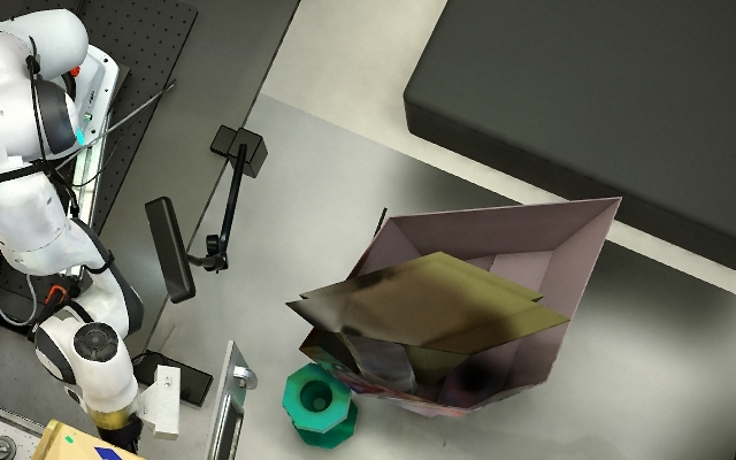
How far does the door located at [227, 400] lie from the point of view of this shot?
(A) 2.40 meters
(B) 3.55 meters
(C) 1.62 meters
(B)
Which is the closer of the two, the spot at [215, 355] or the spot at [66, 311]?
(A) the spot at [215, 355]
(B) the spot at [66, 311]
(B)
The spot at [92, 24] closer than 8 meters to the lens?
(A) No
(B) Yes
(B)
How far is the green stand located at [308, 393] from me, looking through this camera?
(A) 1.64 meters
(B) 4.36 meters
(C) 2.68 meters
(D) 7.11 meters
(B)
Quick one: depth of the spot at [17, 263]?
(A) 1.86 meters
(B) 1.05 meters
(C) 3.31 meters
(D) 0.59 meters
(C)
